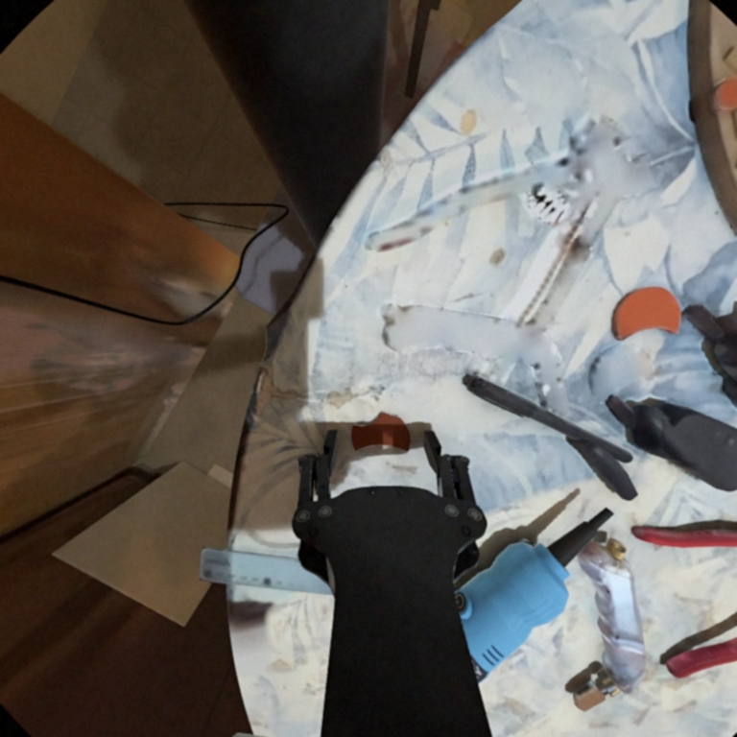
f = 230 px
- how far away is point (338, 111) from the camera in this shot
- 169 millimetres
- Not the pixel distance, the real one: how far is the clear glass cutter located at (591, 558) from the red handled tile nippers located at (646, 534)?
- 55 millimetres
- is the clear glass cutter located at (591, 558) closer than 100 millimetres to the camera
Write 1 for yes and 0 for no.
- 0
